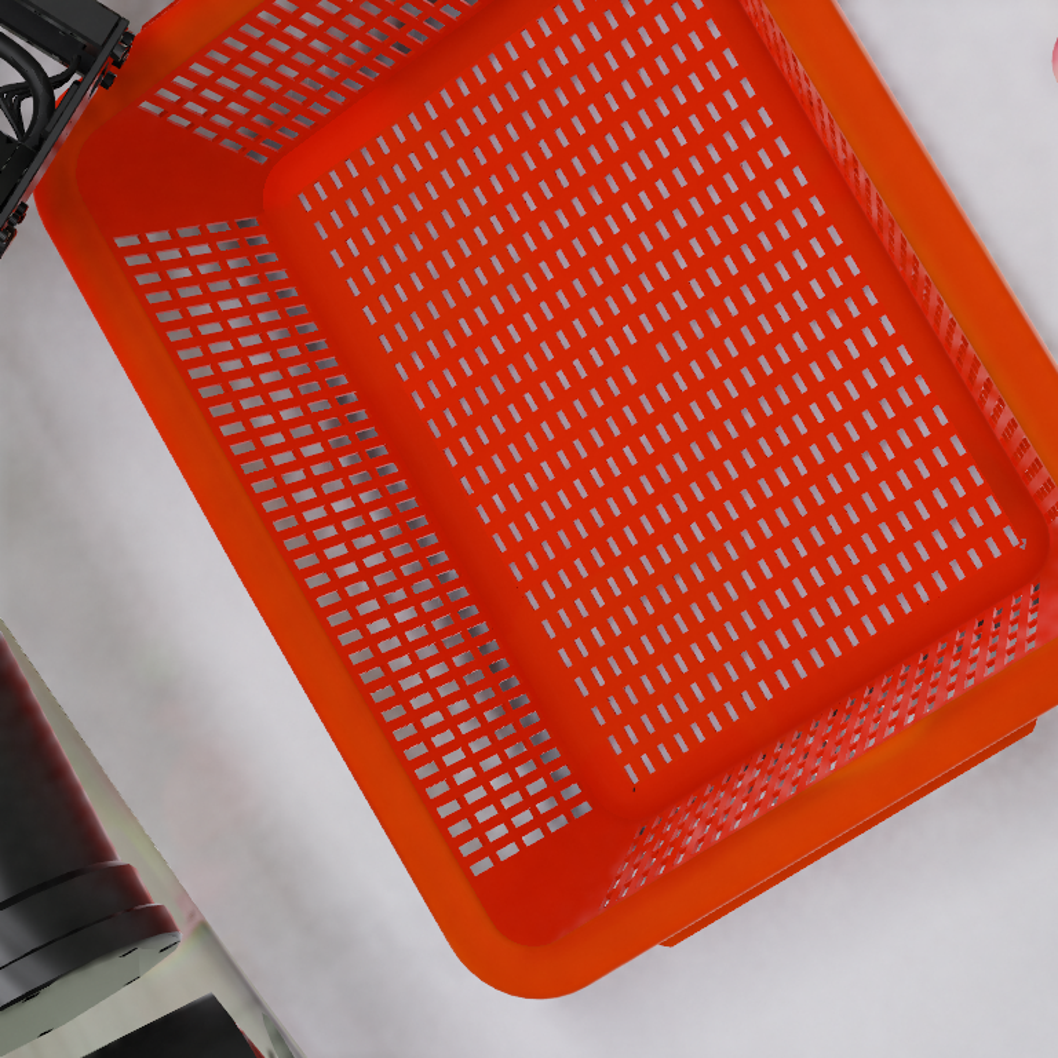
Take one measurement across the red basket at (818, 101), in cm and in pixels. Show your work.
Real size ≈ 25.7 cm
Edge pixels: (239, 578), (943, 176)
Size in the image = sqrt((943 - 239)^2 + (578 - 176)^2) = 811 px
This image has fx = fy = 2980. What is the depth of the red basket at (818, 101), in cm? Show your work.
Distance from the camera = focal length * real size / size in the image = 2980 * 25.7 / 811 = 94.4 cm
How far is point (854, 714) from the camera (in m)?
0.956
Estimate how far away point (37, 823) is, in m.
0.759
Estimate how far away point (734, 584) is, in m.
1.005
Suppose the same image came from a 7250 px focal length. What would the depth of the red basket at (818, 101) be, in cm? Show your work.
Distance from the camera = focal length * real size / size in the image = 7250 * 25.7 / 811 = 229.7 cm
